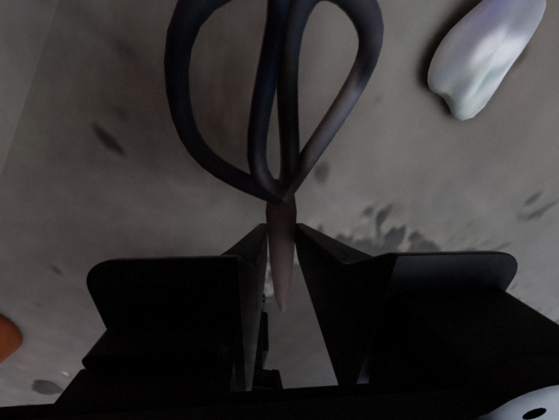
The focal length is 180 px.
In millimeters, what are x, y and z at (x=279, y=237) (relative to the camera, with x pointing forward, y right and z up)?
(108, 0, -17)

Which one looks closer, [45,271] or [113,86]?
[113,86]

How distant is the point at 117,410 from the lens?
0.092 feet

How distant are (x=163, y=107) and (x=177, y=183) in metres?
0.056

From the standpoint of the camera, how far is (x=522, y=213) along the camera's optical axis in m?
0.196

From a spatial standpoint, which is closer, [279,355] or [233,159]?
[233,159]

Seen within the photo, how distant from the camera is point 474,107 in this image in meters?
0.142

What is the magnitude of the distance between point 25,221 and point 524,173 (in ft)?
1.492

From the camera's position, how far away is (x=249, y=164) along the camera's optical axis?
3.65 inches

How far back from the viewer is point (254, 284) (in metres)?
0.057

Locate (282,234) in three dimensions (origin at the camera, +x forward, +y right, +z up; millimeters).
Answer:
(107, 1, -14)

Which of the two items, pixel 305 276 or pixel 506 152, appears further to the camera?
pixel 506 152

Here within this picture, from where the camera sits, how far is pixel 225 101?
0.137 metres

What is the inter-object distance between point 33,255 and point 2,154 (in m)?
0.094

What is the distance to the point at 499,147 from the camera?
0.169m

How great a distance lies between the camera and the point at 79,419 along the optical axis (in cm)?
2.2

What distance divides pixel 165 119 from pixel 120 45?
4.7cm
